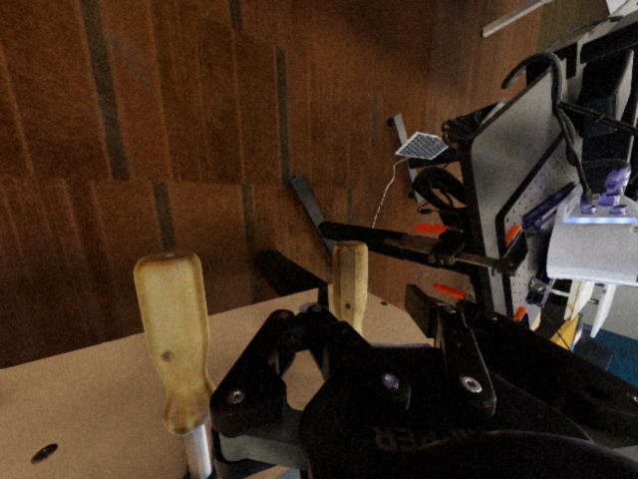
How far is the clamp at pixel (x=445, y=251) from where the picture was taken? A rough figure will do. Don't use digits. thirty-eight centimetres
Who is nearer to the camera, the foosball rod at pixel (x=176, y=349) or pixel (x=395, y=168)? the foosball rod at pixel (x=176, y=349)
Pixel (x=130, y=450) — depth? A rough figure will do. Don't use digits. eighteen centimetres
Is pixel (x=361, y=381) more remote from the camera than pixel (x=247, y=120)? no
